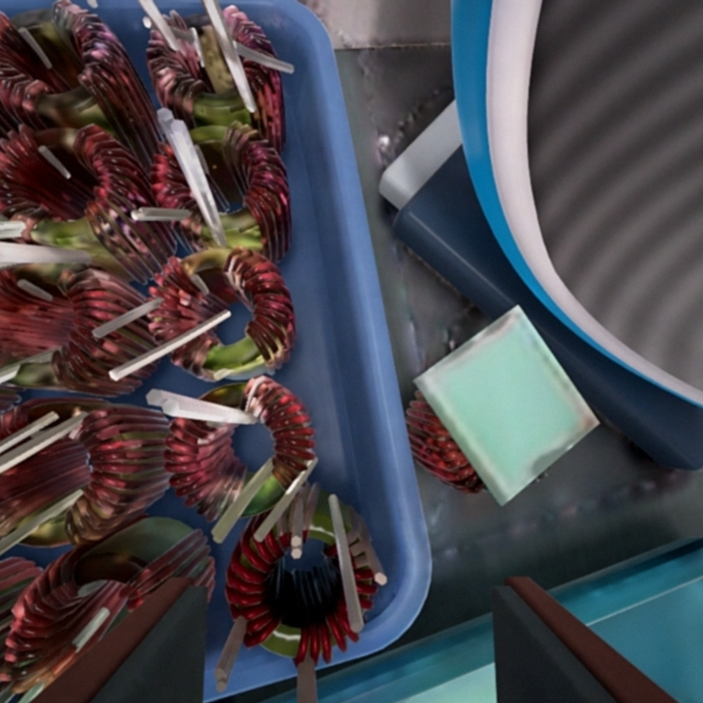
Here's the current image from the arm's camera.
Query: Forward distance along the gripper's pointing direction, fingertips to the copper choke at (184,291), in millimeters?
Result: Something like 33mm.
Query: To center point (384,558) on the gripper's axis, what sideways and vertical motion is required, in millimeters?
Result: In the gripper's frame, pointing the fingers straight at point (384,558) calls for a shift of 14mm to the right and 14mm down.
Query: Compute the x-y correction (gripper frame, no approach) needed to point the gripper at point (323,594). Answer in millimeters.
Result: It's 7mm to the left and 18mm down in the gripper's frame.
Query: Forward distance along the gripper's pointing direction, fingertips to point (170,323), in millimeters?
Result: Something like 31mm.
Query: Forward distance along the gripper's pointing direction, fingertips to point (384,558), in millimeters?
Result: Something like 59mm.
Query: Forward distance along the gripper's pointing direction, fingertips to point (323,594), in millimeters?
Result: Something like 44mm.
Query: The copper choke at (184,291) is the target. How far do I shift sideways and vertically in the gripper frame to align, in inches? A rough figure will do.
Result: You'd move 2in to the left and 3in up.
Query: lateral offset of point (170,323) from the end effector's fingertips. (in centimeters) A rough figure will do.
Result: 5cm to the left or so.
